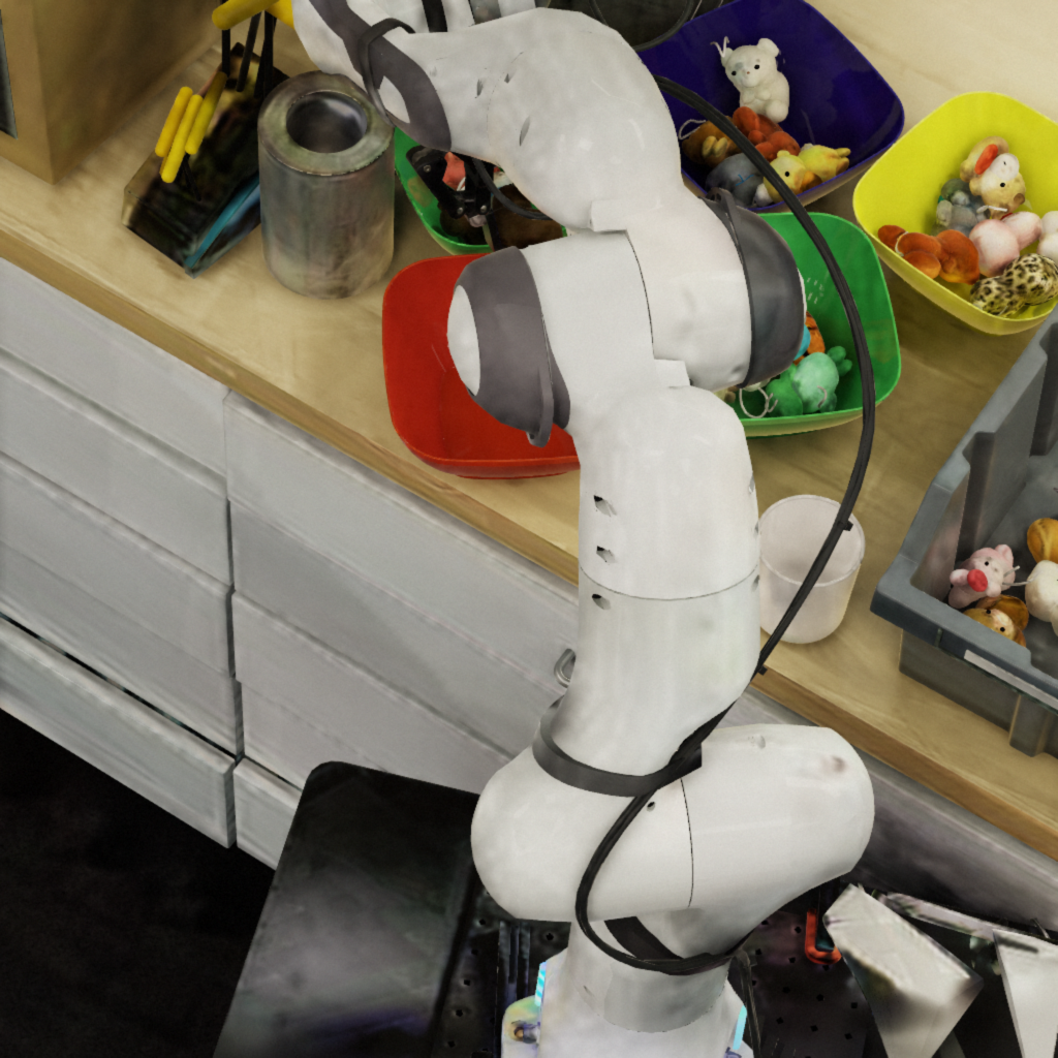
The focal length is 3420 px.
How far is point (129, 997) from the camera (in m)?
3.335
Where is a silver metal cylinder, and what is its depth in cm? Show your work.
Position in the image: (301, 161)
Edge pixels: (259, 184), (394, 184)
Span in the image = 394 - 259 = 135 px
Real span ≈ 10.4 cm
Depth = focal length * real span / span in the image = 3420 * 10.4 / 135 = 263.5 cm
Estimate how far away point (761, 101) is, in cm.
280.4
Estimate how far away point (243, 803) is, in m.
3.225
